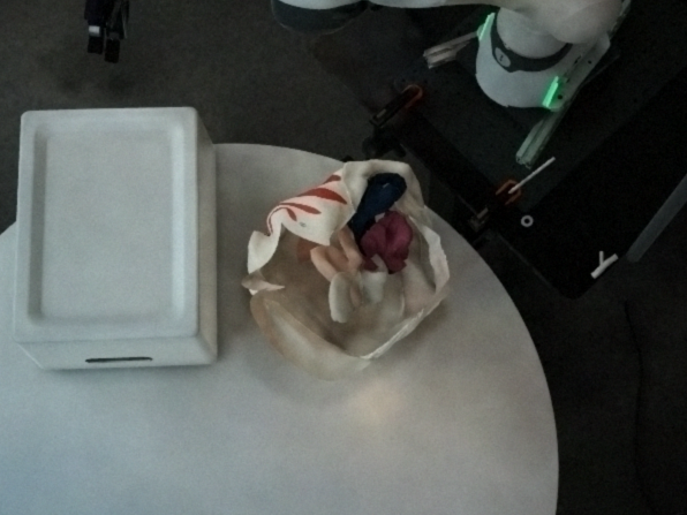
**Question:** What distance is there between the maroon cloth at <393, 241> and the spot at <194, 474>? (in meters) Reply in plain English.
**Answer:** distance from the maroon cloth at <393, 241> to the spot at <194, 474> is roughly 0.46 m

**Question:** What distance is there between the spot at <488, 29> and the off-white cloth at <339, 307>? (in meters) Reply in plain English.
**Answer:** distance from the spot at <488, 29> to the off-white cloth at <339, 307> is roughly 0.50 m

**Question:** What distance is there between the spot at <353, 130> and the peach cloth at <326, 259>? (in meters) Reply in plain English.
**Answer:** distance from the spot at <353, 130> to the peach cloth at <326, 259> is roughly 1.09 m

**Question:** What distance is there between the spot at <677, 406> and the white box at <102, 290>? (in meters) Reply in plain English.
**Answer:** distance from the spot at <677, 406> to the white box at <102, 290> is roughly 1.39 m

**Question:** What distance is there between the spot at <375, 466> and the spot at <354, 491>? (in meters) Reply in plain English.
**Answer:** distance from the spot at <375, 466> to the spot at <354, 491> is roughly 0.05 m

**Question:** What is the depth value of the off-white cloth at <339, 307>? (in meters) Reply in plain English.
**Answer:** Along the camera's viewing axis, the off-white cloth at <339, 307> is 1.64 m out.

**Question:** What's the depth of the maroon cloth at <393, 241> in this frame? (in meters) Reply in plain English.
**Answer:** Measured from the camera, the maroon cloth at <393, 241> is 1.69 m away.

